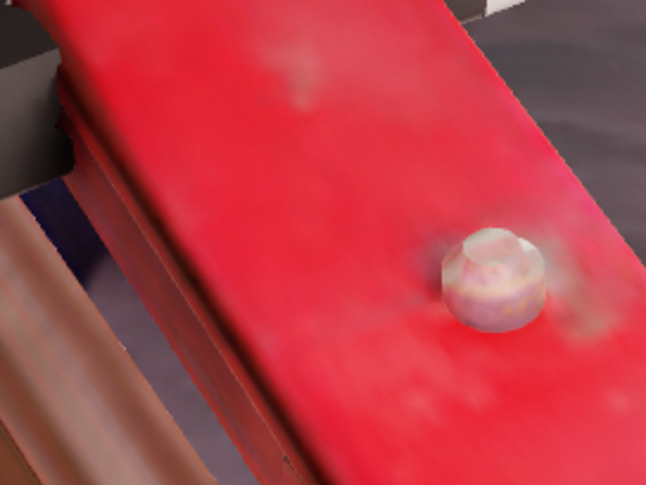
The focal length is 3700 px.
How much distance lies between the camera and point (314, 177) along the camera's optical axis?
0.332m

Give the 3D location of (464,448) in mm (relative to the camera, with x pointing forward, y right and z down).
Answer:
(312, 12, 17)

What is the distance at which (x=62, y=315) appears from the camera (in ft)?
1.611

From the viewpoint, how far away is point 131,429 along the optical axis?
474 mm

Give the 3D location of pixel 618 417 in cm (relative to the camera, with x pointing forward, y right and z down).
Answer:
(31.4, 2.5, 1.5)

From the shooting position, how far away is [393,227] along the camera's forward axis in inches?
12.91

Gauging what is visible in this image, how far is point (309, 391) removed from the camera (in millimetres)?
316

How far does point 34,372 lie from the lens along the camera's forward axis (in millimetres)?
483

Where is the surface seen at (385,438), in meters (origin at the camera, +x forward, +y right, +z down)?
(0.312, 0.005, 0.017)

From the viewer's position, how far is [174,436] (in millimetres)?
472

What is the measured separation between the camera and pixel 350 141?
335mm

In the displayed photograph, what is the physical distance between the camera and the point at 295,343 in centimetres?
31.9
